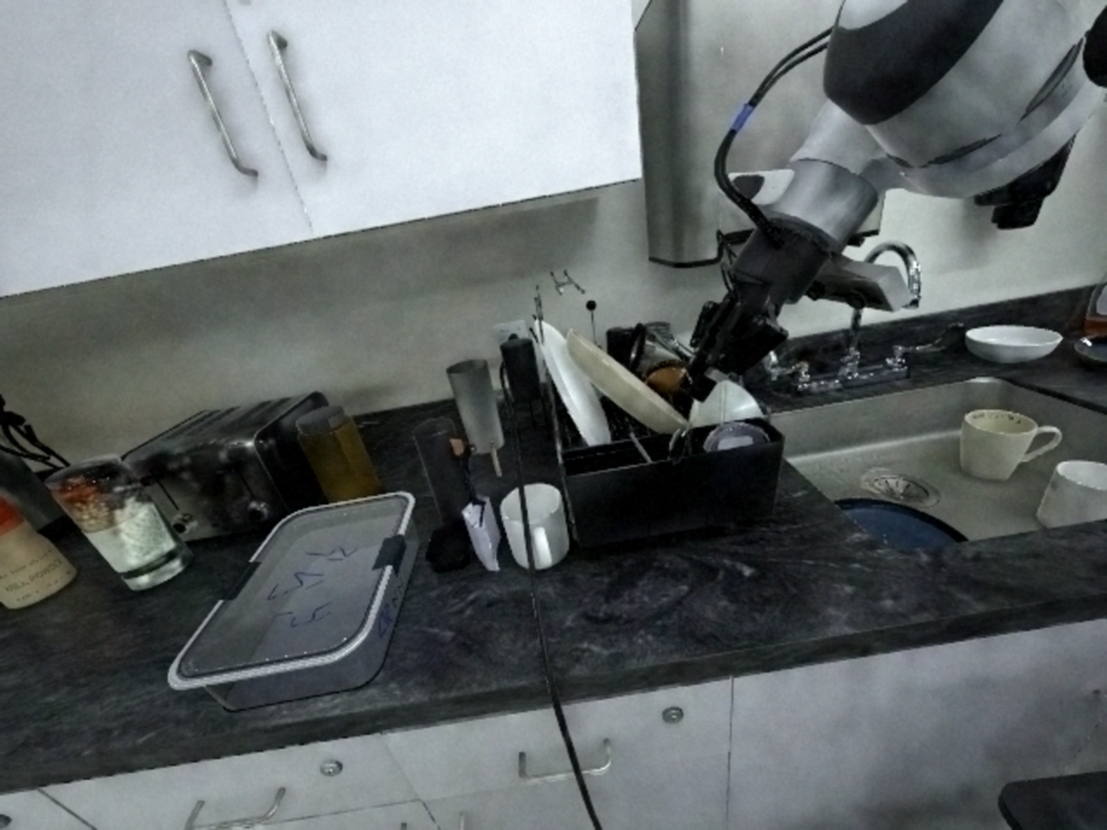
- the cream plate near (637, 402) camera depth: 19 inches
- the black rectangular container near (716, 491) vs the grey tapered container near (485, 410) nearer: The black rectangular container
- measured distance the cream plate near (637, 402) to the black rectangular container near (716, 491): 6 inches
